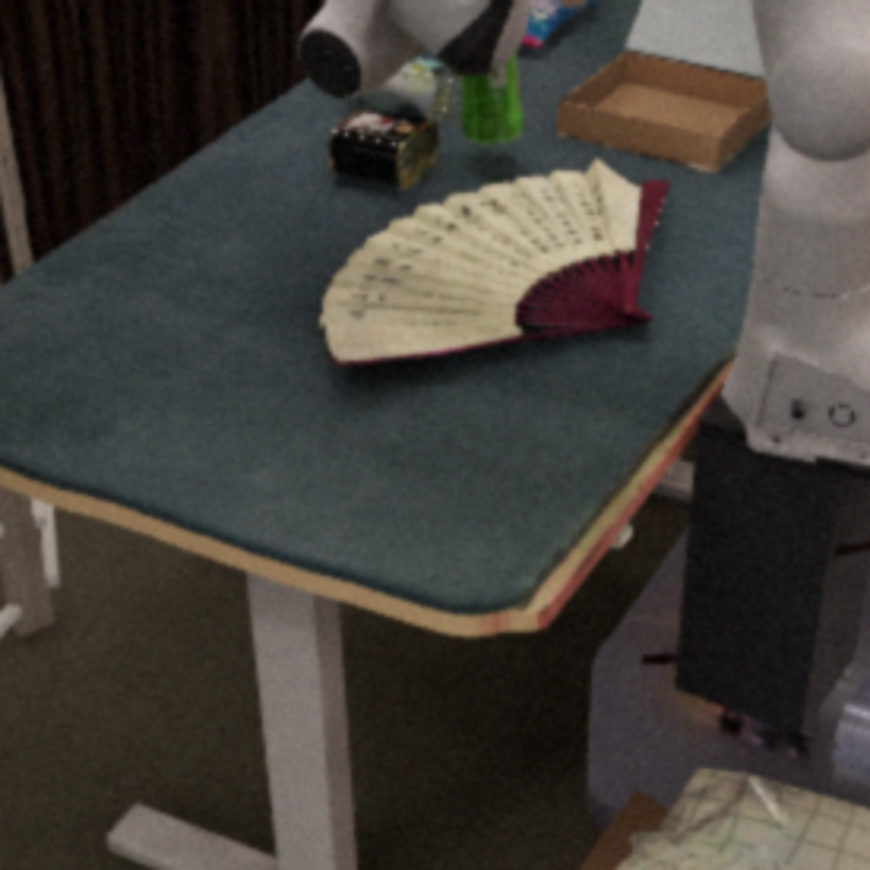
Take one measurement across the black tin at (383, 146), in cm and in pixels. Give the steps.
Real size ≈ 12.8 cm
Edge pixels: (329, 136), (436, 157)
Apparent size = √((436 − 329)² + (157 − 136)²) = 109 px
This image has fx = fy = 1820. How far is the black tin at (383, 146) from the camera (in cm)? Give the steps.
Depth = focal length × real size ÷ apparent size = 1820 × 12.8 ÷ 109 = 213.7 cm
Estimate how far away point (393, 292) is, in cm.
180.6
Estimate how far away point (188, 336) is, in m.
1.78
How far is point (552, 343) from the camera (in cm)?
175.8
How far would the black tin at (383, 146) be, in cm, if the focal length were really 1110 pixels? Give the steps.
Depth = focal length × real size ÷ apparent size = 1110 × 12.8 ÷ 109 = 130.3 cm
